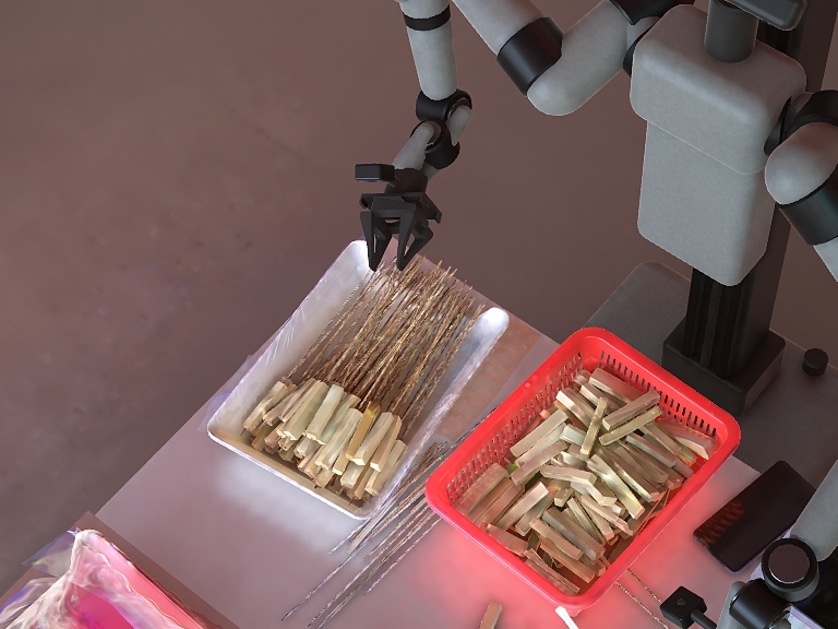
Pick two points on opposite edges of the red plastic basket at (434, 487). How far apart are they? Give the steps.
Actual size ≈ 27.7 cm
Edge pixels: (509, 396), (659, 533)
Size in the image = √((659 - 509)² + (533 - 396)²) = 203 px
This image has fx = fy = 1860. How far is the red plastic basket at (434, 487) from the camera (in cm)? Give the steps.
Distance from the camera = focal length · actual size / size in the image = 1860 · 27.7 / 203 = 253.8 cm
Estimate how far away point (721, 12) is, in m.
2.152
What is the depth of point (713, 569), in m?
2.444
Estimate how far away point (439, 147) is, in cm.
257.2
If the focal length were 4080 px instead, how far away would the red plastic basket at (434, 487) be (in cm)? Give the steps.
Distance from the camera = focal length · actual size / size in the image = 4080 · 27.7 / 203 = 556.7 cm
